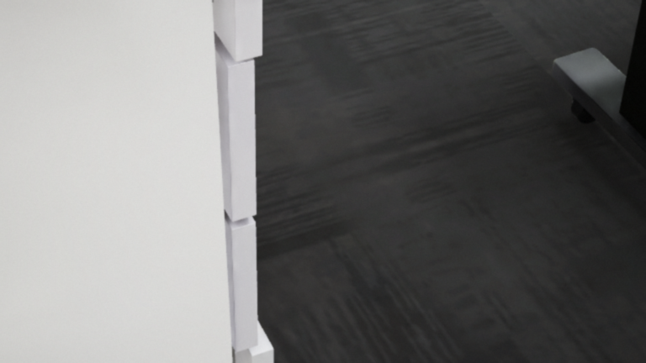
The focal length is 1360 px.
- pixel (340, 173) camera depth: 1.8 metres
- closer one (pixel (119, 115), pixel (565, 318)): pixel (119, 115)
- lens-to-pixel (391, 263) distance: 1.7 metres
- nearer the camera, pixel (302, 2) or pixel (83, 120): pixel (83, 120)
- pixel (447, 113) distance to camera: 1.9 metres
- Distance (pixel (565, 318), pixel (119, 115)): 0.9 metres
